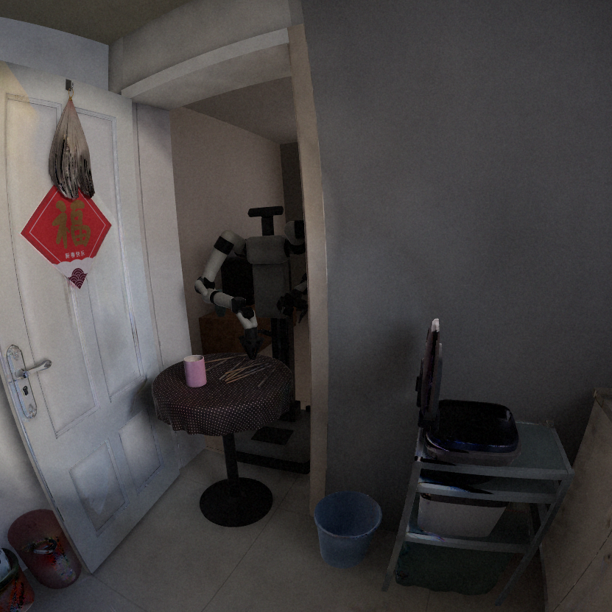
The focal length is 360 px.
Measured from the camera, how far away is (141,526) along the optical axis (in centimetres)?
135.8

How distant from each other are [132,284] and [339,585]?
5.093 ft

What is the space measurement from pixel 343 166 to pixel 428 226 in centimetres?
34.1

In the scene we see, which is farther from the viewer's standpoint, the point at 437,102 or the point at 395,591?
the point at 395,591

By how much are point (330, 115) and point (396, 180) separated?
0.32m

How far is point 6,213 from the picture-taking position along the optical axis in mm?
790

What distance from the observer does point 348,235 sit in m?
1.19

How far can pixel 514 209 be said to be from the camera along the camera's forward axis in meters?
0.98

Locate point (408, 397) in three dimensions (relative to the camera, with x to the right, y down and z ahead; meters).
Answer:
(0.380, 0.324, 1.241)

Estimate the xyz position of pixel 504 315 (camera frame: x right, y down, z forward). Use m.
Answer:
(0.660, 0.021, 1.066)

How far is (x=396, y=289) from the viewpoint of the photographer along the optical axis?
117.7 cm

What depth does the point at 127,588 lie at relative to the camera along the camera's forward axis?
3.229 ft

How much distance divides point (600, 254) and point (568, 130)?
40.1 centimetres

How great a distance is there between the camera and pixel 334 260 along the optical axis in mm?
1228

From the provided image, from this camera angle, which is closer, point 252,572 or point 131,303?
point 252,572

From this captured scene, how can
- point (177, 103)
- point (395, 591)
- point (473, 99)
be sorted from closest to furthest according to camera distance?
point (473, 99)
point (395, 591)
point (177, 103)

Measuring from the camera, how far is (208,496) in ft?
5.28
